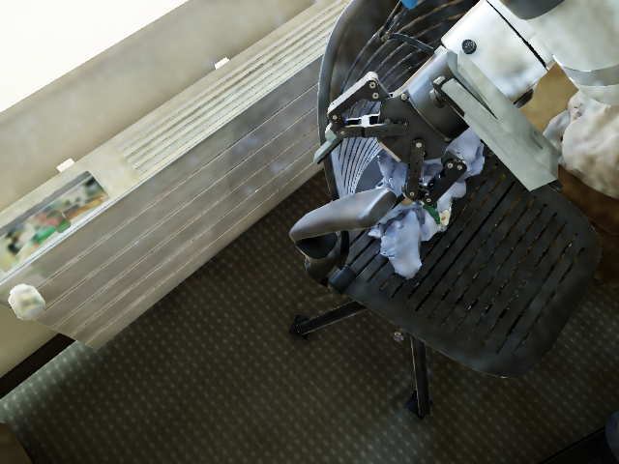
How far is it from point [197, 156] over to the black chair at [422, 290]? 49.3 cm
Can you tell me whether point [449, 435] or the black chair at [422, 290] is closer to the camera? The black chair at [422, 290]
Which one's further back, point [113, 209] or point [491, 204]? Point [491, 204]
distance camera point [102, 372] 131.8 cm
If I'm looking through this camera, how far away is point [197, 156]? 90.2 cm
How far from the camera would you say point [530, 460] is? 122.2 cm
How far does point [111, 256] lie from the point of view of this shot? 92.9 cm
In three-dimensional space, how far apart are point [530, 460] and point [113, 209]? 115.3 cm
